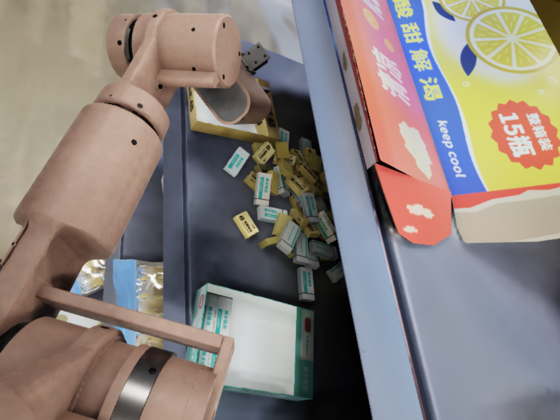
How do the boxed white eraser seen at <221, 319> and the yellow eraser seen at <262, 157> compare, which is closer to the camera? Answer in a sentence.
The boxed white eraser is closer.
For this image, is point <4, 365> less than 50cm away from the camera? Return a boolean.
true
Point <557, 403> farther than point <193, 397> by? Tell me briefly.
8.1cm.
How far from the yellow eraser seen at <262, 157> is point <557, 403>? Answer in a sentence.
It's about 50.3cm.
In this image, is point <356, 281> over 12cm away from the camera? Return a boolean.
true
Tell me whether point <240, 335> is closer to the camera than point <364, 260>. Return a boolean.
false
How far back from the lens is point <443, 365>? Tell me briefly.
Roughly 24.6cm from the viewpoint.
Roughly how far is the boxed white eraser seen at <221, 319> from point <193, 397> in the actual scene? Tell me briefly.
Just about 31.6cm.
